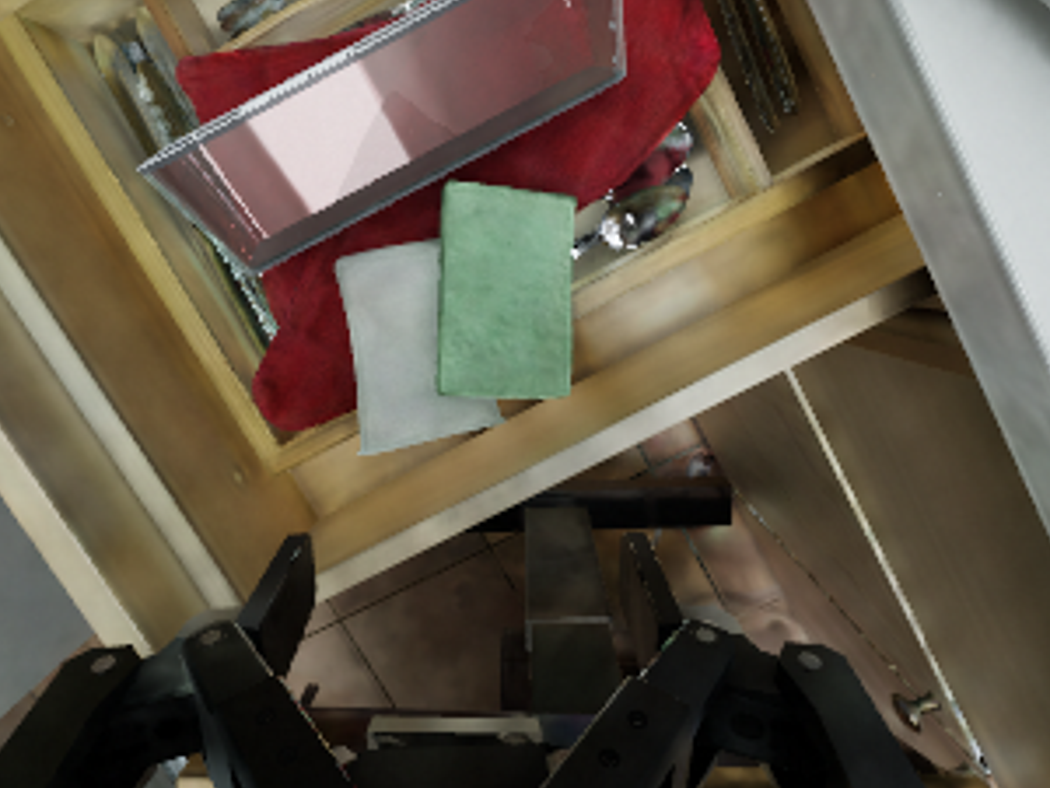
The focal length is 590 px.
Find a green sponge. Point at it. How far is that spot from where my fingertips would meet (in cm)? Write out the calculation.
Where the fingertips would meet: at (468, 539), depth ≈ 17.9 cm
Green sponge: at (502, 334), depth ≈ 29.6 cm
Forward = object depth - fingertip depth = 29.6 - 17.9 = 11.7 cm
Right of the fingertips ≈ 1.3 cm
Down from the fingertips ≈ -6.5 cm
Distance = √(forward² + right² + down²) = √(11.7² + 1.3² + (-6.5)²) = 13.4 cm
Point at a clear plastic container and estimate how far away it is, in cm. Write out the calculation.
Location: (274, 183)
Edges: (373, 35), (447, 172)
Apparent size = √((447 - 373)² + (172 - 35)²) = 156 px
Physical size ≈ 6.3 cm
Depth = focal length · physical size / apparent size = 590 · 6.3 / 156 = 23.8 cm
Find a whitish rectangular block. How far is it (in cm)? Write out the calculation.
Location: (407, 288)
Edges: (386, 248), (433, 441)
Apparent size = √((433 - 386)² + (441 - 248)²) = 199 px
Physical size ≈ 10.3 cm
Depth = focal length · physical size / apparent size = 590 · 10.3 / 199 = 30.5 cm
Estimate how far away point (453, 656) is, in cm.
122.4
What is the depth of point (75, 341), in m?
0.287
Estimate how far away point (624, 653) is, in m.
0.984
